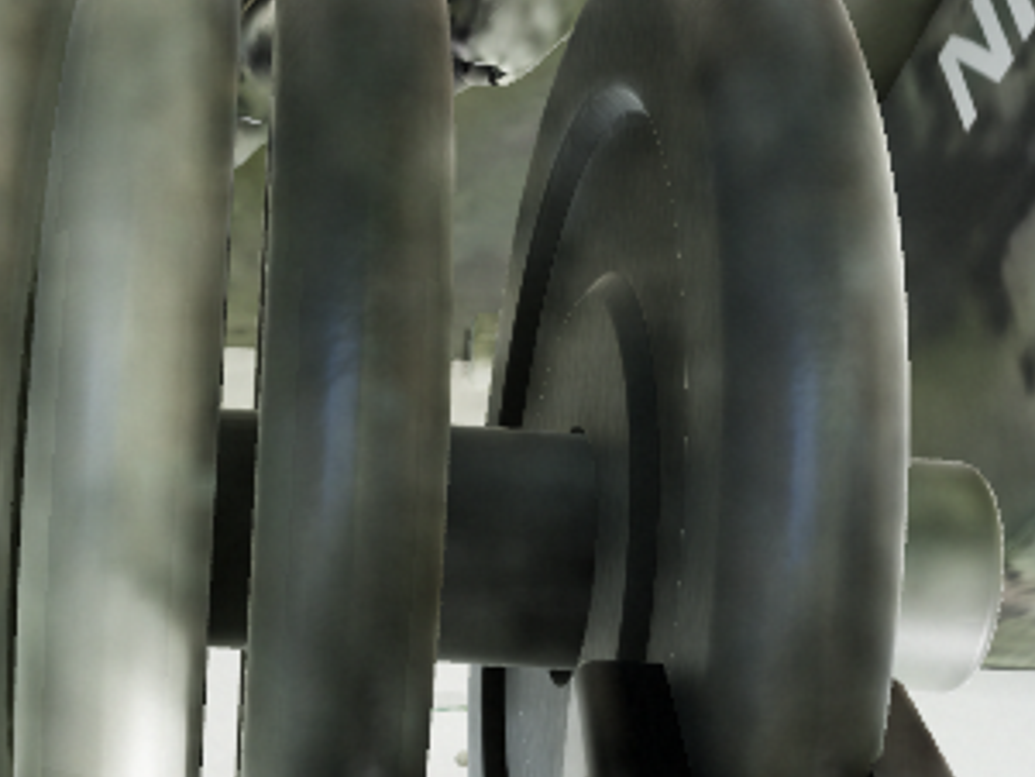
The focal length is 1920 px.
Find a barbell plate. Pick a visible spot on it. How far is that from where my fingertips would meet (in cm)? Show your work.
Where the fingertips would meet: at (722, 770), depth ≈ 16.9 cm
Barbell plate: at (324, 252), depth ≈ 14.3 cm
Forward = object depth - fingertip depth = 14.3 - 16.9 = -2.6 cm
Right of the fingertips ≈ -3.4 cm
Down from the fingertips ≈ -4.0 cm
Straight-line distance = √(forward² + right² + down²) = √((-2.6)² + (-3.4)² + (-4.0)²) = 5.9 cm
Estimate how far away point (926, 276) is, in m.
1.623
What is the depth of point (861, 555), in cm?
14.2
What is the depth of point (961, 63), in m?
1.569
